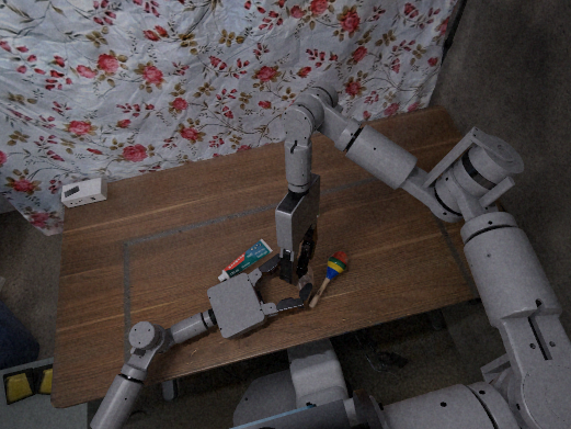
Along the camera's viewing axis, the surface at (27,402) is 62.2 inches out.
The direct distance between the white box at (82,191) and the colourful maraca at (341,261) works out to 36.9 inches.
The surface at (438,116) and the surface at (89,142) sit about 49.4 inches from each other.
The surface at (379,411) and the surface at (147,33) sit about 39.8 inches from each other.
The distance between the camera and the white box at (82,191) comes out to 50.5 inches.
